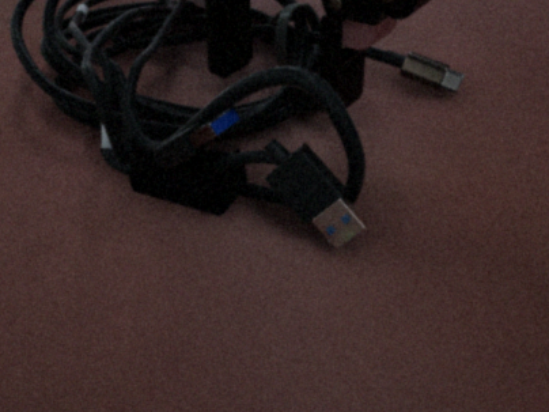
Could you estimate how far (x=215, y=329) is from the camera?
159 mm

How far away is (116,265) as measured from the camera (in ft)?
0.586

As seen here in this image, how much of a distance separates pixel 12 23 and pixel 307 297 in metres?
0.185

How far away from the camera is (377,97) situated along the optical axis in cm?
25.2

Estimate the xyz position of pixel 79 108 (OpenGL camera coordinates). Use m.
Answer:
(-0.076, 0.038, -0.220)

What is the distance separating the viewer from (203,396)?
14.3cm

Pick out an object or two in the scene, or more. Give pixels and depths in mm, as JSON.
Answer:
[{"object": "black cable", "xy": [298, 189], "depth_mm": 172}]

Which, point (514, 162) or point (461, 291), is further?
point (514, 162)

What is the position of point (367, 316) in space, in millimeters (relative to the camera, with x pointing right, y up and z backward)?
(26, -31, -162)

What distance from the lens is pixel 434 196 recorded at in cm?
20.0

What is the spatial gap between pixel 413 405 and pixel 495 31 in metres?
0.219

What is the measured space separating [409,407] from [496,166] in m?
0.106

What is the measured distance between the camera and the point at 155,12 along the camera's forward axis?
10.22 inches

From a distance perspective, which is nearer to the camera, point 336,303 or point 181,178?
point 336,303

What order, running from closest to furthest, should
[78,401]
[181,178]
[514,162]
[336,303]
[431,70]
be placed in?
[78,401]
[336,303]
[181,178]
[514,162]
[431,70]

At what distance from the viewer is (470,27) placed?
11.82 inches

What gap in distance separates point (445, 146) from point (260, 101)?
2.94 inches

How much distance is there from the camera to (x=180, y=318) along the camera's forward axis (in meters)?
0.162
